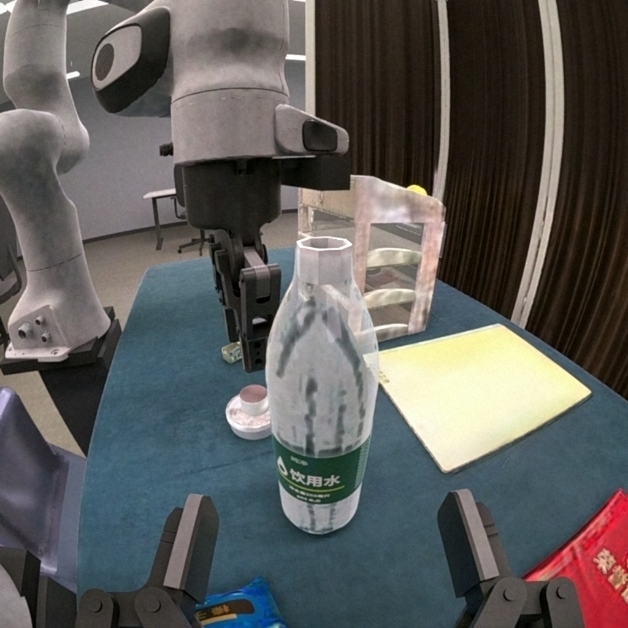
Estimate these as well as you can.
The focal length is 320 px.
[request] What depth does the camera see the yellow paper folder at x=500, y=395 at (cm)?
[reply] ~35.6 centimetres
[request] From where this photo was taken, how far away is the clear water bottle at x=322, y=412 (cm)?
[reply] ~14.7 centimetres
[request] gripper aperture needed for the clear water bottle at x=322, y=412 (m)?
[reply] ~0.056 metres
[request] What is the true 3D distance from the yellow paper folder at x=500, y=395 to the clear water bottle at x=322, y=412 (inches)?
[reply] ~12.5 inches
